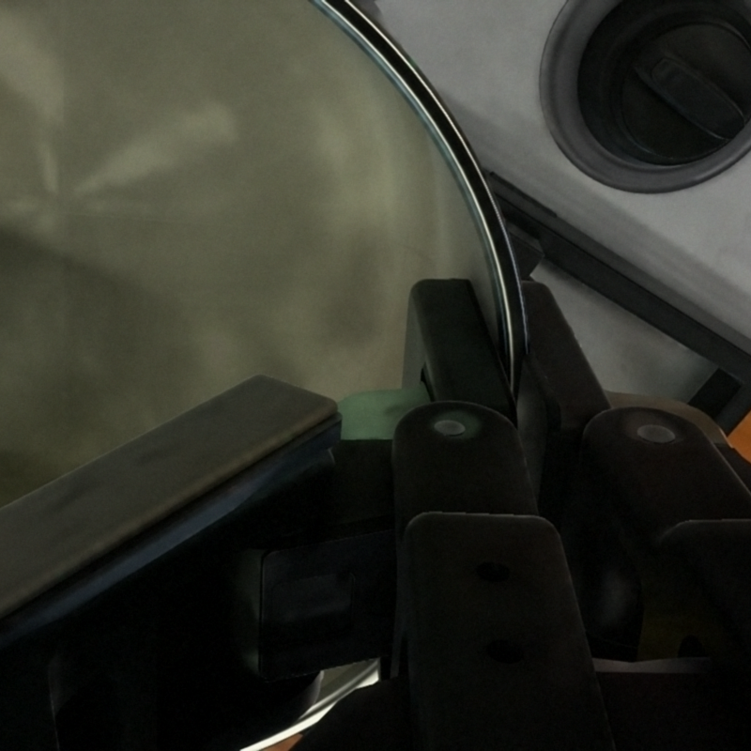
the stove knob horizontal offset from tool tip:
5.8 cm right
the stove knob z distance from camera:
24.8 cm
